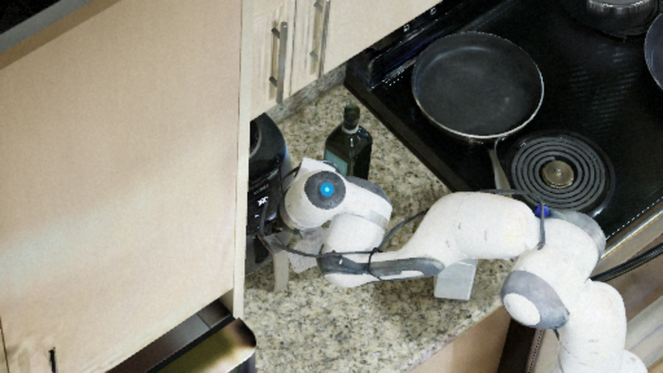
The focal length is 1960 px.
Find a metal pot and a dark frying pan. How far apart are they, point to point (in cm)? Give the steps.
Metal pot: at (618, 18), depth ~ 415.0 cm
Dark frying pan: at (460, 78), depth ~ 409.3 cm
Offset across the image ~ 36.2 cm
Depth offset = 415.0 - 409.3 = 5.7 cm
Total distance = sqrt(offset across the image**2 + depth offset**2) = sqrt(36.2**2 + 5.7**2) = 36.6 cm
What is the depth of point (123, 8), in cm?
215.0
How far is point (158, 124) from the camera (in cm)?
237.4
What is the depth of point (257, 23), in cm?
314.3
